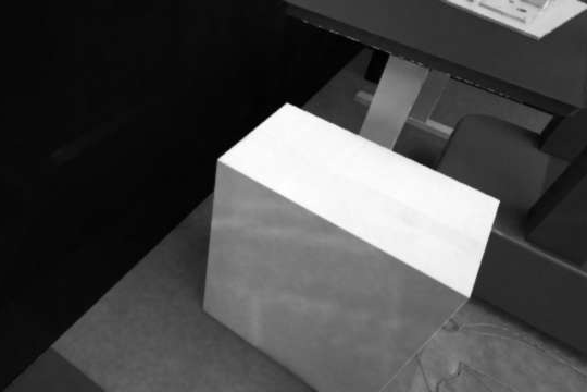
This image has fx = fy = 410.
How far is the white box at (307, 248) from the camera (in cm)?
75.8
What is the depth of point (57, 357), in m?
1.056
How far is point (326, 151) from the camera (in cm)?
85.2
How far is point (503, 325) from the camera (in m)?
1.282
